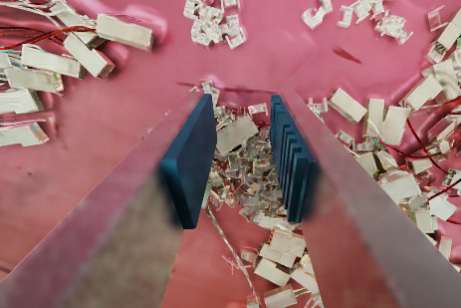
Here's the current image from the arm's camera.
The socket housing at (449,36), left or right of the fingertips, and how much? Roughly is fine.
13 centimetres right
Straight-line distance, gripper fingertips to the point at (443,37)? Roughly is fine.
14 centimetres
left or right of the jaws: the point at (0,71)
Left
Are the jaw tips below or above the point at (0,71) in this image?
Below
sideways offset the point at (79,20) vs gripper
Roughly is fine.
9 centimetres left
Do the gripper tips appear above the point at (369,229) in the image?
Yes
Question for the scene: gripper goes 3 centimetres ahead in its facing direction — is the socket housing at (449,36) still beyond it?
Yes
